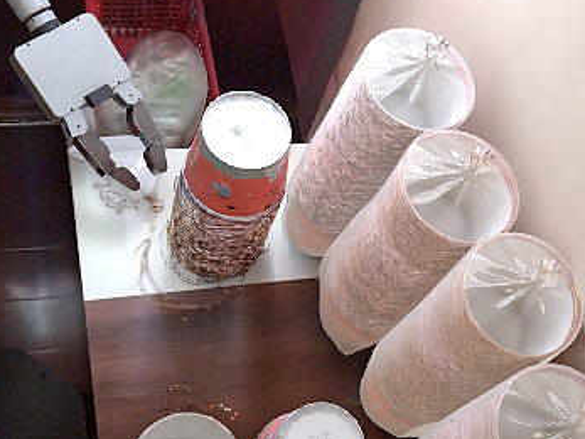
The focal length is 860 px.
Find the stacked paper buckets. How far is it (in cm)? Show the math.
Pixel: (250, 161)
Endpoints: (217, 214), (269, 98)
Span in pixels = √((269 - 217)² + (214 - 98)²) = 127 px
Actual span ≈ 19.5 cm
Distance from the camera = focal length · actual span / span in pixels = 860 · 19.5 / 127 = 132.0 cm
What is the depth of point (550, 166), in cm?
115.9
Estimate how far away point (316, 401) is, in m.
1.483
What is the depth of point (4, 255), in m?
2.055
